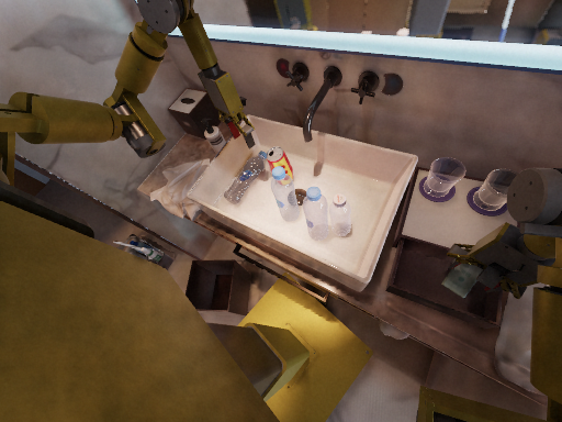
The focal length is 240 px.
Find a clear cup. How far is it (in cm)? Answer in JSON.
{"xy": [441, 176], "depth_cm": 64.6}
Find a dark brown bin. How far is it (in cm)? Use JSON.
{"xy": [203, 292], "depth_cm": 138.2}
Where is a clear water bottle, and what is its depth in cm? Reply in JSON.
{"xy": [249, 170], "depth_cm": 84.1}
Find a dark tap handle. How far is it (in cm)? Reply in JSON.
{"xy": [296, 68], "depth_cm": 69.5}
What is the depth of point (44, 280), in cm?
16.6
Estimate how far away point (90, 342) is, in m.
0.154
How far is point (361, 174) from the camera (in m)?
0.777
